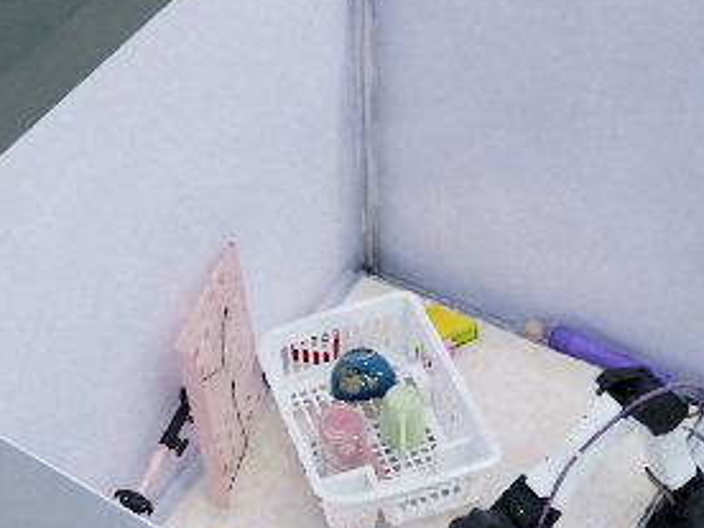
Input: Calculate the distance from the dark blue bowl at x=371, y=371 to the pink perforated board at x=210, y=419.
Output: 0.37 m.
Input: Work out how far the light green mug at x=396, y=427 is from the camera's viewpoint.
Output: 2.61 m.
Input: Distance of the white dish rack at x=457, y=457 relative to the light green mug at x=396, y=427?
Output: 0.12 m.
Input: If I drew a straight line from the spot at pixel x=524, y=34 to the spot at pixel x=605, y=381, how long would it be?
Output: 0.62 m.
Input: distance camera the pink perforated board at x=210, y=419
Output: 2.41 m.
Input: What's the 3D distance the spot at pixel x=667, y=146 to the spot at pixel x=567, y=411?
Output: 0.55 m.
